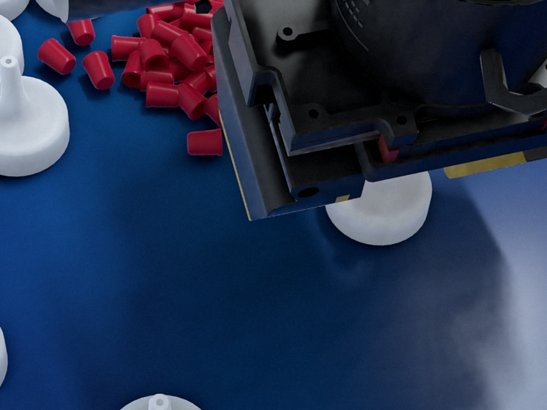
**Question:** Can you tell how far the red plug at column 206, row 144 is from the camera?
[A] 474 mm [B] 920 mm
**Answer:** [A] 474 mm

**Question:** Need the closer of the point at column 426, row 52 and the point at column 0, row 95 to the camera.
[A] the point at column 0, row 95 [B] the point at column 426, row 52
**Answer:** [B] the point at column 426, row 52

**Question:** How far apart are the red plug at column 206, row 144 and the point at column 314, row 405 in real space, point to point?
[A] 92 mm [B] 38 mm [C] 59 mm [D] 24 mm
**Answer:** [A] 92 mm

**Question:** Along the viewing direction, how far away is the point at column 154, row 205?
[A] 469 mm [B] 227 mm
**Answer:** [A] 469 mm

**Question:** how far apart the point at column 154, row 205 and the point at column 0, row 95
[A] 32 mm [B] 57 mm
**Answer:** [B] 57 mm

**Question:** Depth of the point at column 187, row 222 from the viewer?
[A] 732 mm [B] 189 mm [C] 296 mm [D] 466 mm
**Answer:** [D] 466 mm

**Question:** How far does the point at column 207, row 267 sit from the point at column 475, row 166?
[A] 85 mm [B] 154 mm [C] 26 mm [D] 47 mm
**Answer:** [A] 85 mm

